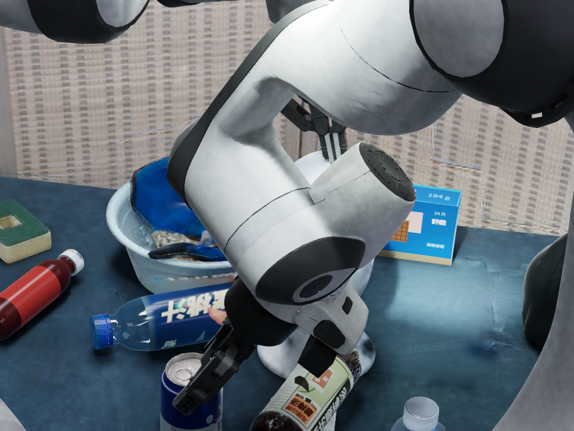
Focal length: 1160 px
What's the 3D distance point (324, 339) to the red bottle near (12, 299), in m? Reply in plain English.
I'd say 0.49 m.
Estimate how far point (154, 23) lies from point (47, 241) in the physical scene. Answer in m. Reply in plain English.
It comes to 0.38 m.
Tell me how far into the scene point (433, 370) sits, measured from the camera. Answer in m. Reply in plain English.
1.41 m.
